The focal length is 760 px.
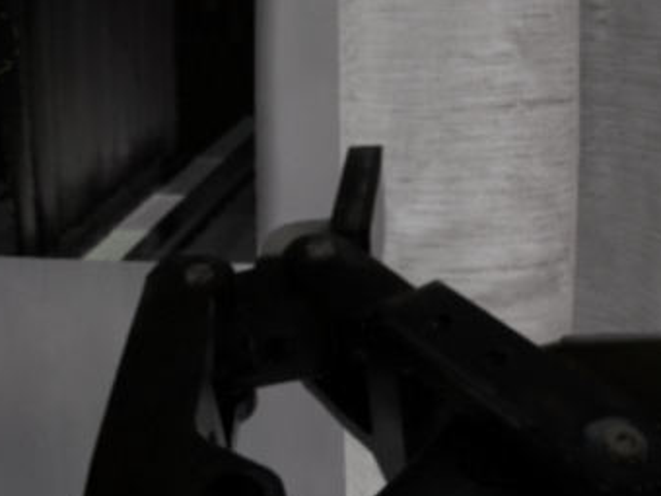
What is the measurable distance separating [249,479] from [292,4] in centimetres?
134.1

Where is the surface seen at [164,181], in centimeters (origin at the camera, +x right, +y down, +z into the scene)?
(-31.2, -12.0, 139.1)

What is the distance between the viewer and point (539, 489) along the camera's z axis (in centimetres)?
7.8

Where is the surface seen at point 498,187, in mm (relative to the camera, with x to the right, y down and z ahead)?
(54, -19, 239)

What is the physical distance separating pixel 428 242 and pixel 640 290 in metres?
0.14

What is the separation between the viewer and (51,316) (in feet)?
5.06

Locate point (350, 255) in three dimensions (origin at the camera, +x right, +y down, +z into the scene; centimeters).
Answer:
(0.3, 0.1, 11.5)

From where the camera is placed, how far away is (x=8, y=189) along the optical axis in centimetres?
141.6

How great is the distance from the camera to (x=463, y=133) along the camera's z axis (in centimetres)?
23.5

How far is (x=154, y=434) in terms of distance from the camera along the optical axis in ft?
0.28

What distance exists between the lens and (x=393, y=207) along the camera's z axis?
0.822 feet

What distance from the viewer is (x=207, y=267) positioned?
11.4 cm

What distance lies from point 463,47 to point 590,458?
177mm

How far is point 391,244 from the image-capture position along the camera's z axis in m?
0.25

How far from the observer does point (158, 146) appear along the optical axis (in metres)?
1.37
